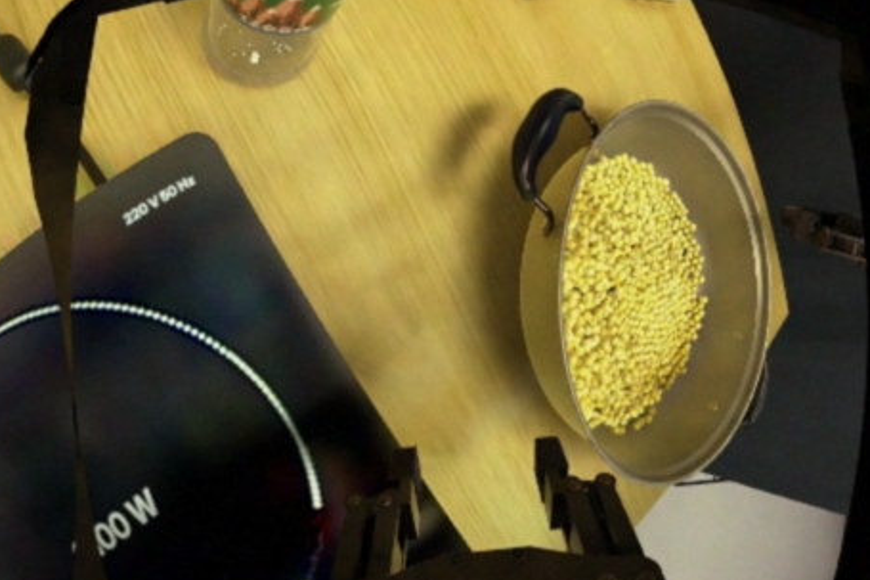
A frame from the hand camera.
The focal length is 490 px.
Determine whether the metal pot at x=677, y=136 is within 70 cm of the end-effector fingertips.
Yes.

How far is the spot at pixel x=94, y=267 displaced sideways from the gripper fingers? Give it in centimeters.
Left: 15.8 cm.

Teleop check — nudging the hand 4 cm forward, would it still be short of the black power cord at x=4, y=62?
Yes.

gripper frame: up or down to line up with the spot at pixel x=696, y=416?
Down.

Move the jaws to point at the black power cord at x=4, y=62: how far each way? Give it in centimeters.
Left: 22.8 cm and up: 17.5 cm.

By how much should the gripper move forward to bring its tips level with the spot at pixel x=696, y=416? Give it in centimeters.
Approx. 17.5 cm.

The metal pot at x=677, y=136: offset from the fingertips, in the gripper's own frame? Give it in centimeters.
Right: 17.6 cm, up: 10.9 cm and forward: 23.2 cm.

